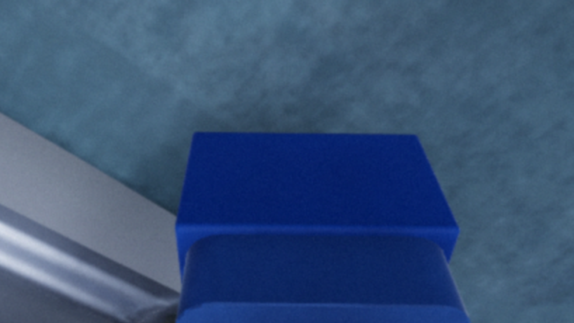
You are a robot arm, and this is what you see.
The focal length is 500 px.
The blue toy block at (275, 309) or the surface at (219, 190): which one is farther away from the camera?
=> surface at (219, 190)
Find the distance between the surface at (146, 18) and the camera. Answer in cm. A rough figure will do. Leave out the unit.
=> 20
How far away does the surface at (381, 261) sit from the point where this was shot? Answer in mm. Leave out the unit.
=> 107
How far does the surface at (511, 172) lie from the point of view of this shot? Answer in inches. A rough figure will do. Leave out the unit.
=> 10
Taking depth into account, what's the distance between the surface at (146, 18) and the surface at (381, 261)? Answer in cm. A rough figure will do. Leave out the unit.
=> 14
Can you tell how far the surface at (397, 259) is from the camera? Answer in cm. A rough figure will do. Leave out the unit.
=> 11
